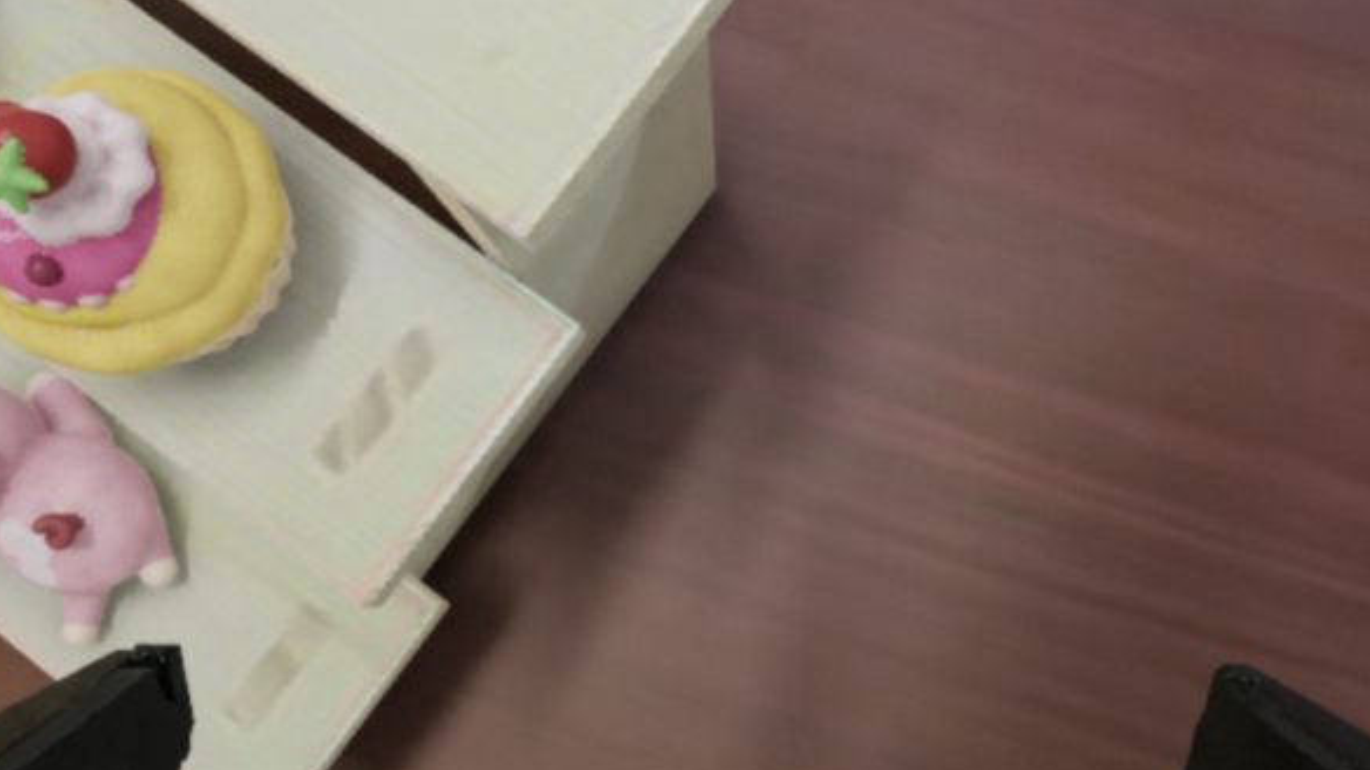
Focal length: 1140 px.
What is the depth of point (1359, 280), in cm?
33.1
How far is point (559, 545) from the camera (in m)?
0.32
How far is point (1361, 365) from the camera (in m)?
0.33
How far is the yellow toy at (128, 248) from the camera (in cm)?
18.8
